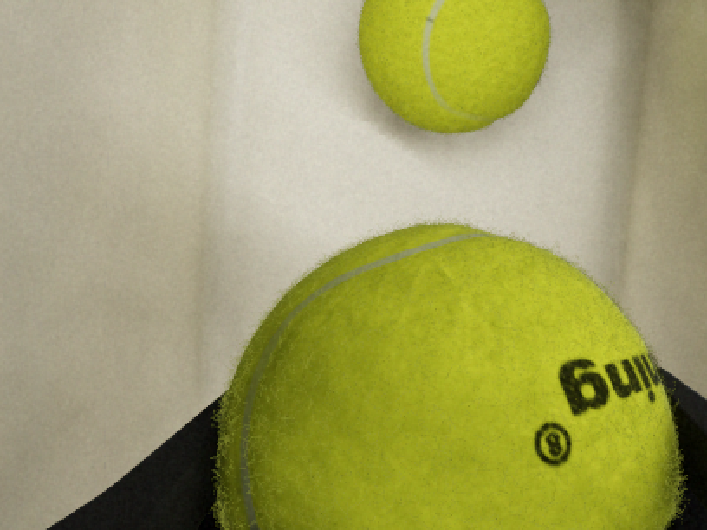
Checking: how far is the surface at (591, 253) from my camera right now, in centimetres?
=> 27.4
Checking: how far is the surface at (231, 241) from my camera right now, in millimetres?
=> 291
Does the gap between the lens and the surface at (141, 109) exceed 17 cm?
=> yes
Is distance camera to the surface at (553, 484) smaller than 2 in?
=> no
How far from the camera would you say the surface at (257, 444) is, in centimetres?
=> 8.7
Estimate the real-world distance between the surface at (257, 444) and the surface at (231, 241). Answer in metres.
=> 0.211
